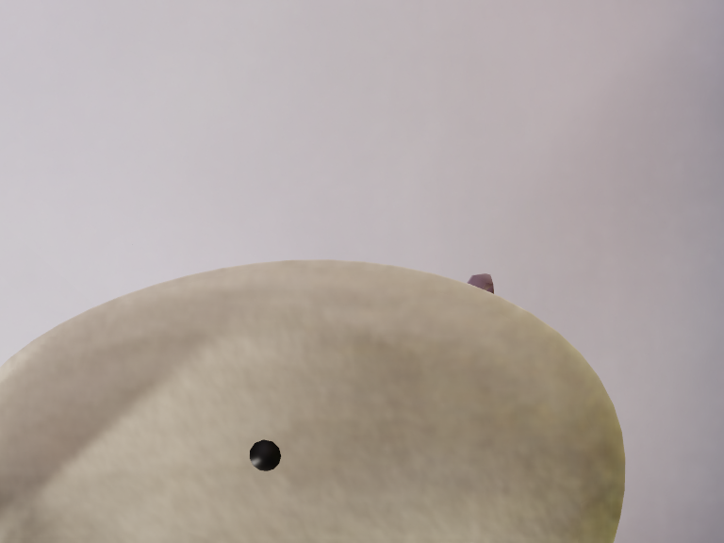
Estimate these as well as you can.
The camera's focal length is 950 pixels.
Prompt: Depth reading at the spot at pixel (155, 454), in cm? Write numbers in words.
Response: Nine centimetres

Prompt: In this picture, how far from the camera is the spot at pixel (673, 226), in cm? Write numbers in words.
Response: Fifty-seven centimetres

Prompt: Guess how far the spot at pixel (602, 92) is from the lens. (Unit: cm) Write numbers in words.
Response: Fifty-seven centimetres

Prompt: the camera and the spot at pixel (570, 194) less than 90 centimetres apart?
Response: Yes

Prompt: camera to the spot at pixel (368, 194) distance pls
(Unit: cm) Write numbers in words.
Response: Fifty-seven centimetres

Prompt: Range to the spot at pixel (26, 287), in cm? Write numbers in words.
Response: Fifty-eight centimetres

